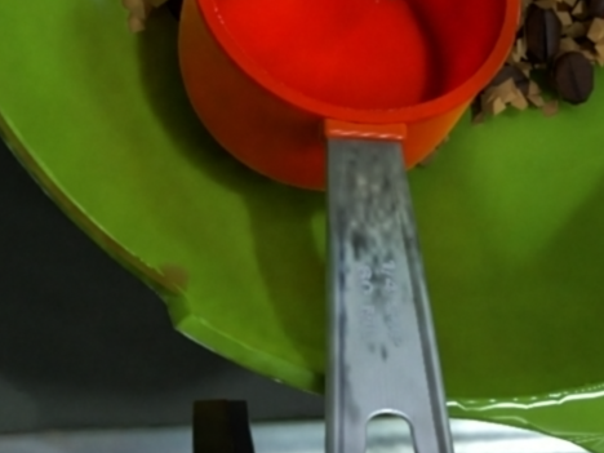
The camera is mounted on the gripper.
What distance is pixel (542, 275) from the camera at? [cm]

24.6 centimeters

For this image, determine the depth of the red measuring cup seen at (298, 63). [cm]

25.5 centimeters

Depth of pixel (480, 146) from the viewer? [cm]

26.8 centimeters

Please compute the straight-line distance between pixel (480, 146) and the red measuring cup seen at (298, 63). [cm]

4.4 centimeters

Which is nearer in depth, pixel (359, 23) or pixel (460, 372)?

pixel (460, 372)

